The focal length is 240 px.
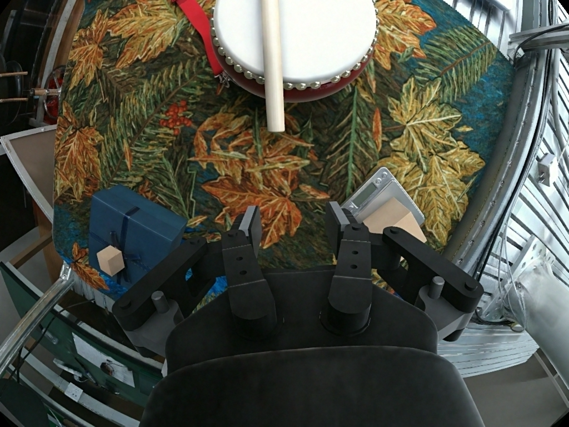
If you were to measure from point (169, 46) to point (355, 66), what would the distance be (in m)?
0.27

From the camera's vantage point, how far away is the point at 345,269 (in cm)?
7.6

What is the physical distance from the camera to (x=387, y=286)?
0.42 m

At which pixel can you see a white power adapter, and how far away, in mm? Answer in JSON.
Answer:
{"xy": [547, 172], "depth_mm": 229}

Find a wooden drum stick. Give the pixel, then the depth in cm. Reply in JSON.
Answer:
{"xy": [274, 110], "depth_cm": 18.7}

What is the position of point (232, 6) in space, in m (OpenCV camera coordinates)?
(-0.048, -0.191, 0.160)

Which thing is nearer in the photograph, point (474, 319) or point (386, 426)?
point (386, 426)

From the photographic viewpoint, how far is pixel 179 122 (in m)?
0.31

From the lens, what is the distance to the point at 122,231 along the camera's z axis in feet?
0.97

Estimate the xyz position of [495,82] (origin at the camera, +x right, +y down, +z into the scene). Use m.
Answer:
(0.382, -0.237, 0.263)

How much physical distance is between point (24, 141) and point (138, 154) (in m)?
0.71

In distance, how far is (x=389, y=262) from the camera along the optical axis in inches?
4.24

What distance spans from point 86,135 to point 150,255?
9.93 inches

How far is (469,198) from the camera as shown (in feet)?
1.15

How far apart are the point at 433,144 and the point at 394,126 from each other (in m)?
0.08

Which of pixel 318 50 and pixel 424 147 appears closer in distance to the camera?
pixel 318 50

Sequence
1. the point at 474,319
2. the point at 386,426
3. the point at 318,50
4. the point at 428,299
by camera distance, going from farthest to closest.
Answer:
the point at 474,319 → the point at 318,50 → the point at 428,299 → the point at 386,426

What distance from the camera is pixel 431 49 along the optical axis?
258 mm

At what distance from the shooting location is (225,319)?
66 millimetres
